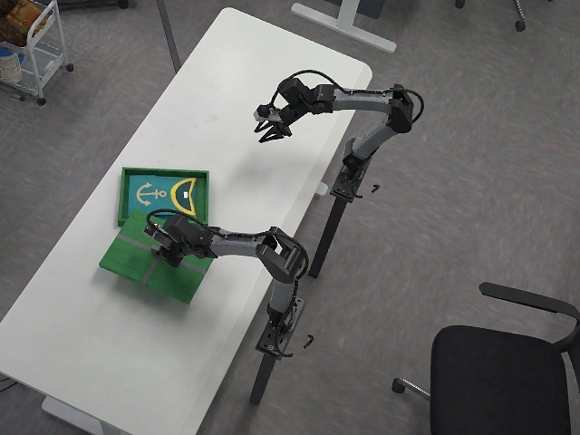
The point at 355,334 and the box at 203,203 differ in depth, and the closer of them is the box at 203,203.
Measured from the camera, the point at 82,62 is 11.8 ft away.
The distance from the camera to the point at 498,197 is 11.6 ft.
